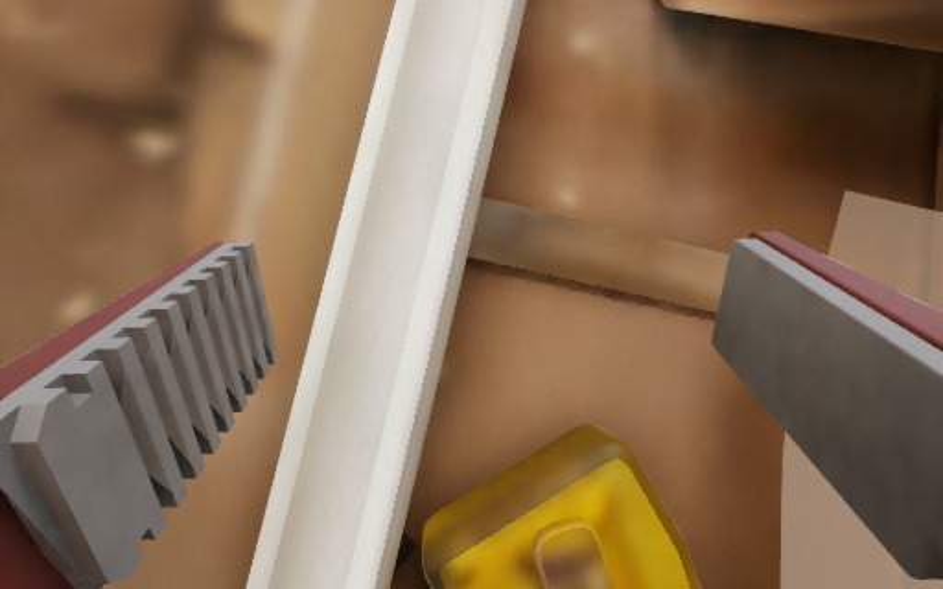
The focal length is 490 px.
<question>What horizontal-and-vertical displacement aligns the gripper with the surface at x=35, y=19?</question>
<answer>12.7 cm to the left, 4.5 cm up.</answer>
<question>Could you tell me how far to the left or right the small flat strip at x=632, y=254 is from the fingers?</question>
<answer>4.4 cm to the right.</answer>
<question>In this wrist-cam shot, is the surface at x=628, y=188 on the left or the right side of the fingers?</question>
<answer>Right.</answer>
<question>Looking at the image, does the surface at x=886, y=164 sit to the right of the end effector? Yes or no?</question>
<answer>Yes.</answer>
<question>how far is the small flat strip at x=632, y=254 in front of gripper along the direction its pointing</question>
<answer>6.8 cm.</answer>
